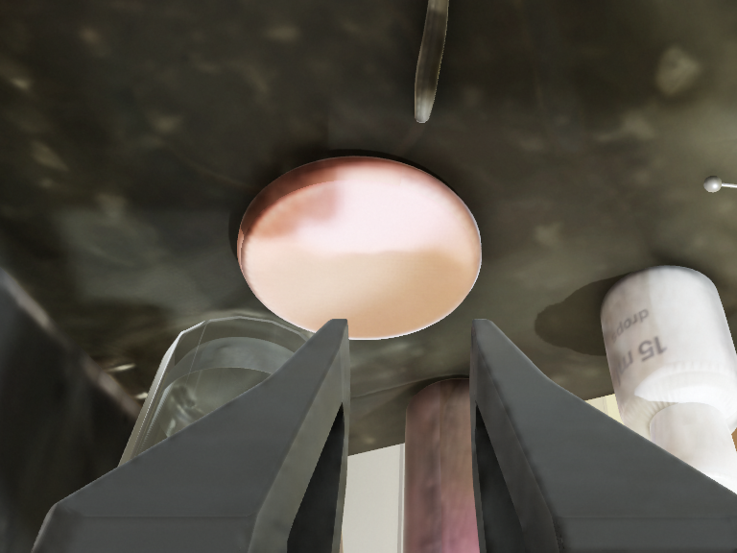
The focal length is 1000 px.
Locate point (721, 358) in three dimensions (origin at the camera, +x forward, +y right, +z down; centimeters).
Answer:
(22.8, 8.2, 1.9)

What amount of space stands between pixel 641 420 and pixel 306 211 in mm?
92

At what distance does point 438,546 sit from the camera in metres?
0.246

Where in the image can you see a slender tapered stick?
(432,39)

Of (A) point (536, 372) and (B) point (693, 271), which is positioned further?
(B) point (693, 271)

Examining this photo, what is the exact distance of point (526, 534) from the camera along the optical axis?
103mm

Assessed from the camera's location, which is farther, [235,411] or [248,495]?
[235,411]

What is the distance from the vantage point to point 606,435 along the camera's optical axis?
4.18 inches

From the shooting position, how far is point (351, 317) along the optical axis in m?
0.249

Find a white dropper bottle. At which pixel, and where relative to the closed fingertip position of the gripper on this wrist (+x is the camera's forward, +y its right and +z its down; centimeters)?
(689, 343), offset (6.6, 6.8, 0.3)

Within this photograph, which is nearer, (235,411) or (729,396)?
(235,411)

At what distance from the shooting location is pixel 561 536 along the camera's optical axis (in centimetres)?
8.5

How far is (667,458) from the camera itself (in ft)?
0.327

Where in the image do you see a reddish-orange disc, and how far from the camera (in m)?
[400,252], 0.232 m

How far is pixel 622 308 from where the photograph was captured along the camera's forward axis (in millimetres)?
246

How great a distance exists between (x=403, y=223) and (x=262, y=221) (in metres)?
0.032

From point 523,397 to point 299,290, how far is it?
12.9 cm

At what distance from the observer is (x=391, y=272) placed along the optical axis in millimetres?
237

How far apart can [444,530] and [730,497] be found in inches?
6.48

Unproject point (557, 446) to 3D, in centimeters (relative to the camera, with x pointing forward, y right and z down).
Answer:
(10.3, 2.0, 1.8)

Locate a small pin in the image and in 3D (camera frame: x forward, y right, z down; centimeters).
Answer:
(713, 182), at (22.5, 7.8, -2.1)
